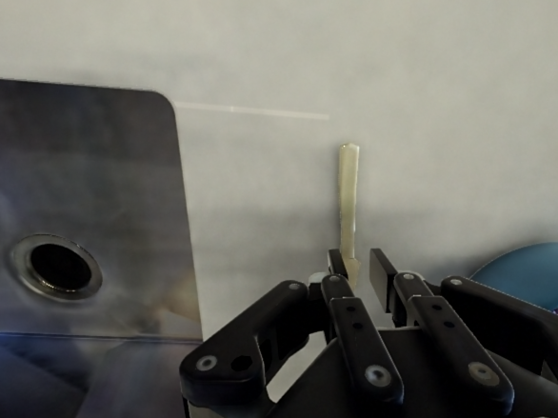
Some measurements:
Q1. Should the arm shift up or down, in the image from its camera, to be aimed at the knife?
A1. up

Q2. Which side would I find point [433, 163] on relative to my fingers, left or right?
A2. right

Q3. Does the end effector have to travel left to line up with point [551, 115]?
A3. No

